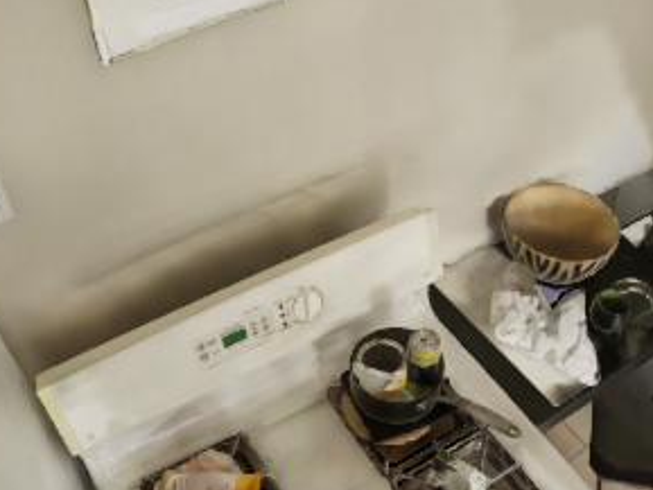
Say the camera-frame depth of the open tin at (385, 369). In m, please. It's about 1.18 m away.
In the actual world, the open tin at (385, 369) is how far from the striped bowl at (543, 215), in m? Straight line: 0.83 m.
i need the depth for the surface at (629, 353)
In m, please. Around 1.51 m.
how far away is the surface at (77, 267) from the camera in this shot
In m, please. 1.13 m.
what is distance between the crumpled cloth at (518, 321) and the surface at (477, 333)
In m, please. Around 0.10 m.
